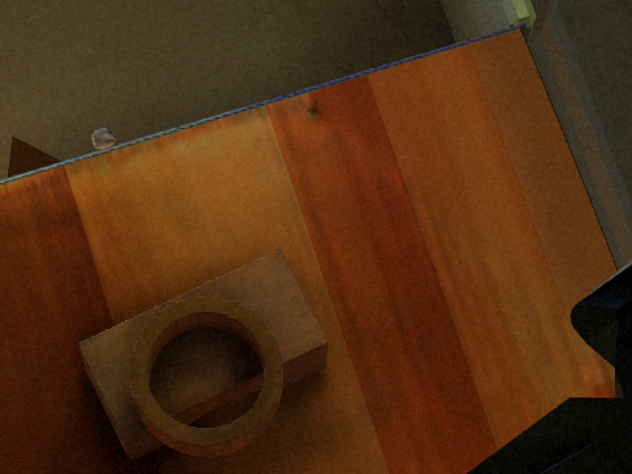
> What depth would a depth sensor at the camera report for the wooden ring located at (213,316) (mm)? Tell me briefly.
675 mm from the camera.
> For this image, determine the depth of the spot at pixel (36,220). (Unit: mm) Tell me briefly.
Roughly 726 mm from the viewpoint.
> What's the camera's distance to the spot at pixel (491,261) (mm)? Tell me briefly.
It's 725 mm away.
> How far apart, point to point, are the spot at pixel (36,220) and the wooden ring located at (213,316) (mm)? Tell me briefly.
Approximately 77 mm.
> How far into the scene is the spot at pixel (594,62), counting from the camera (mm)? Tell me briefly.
That's 1318 mm.
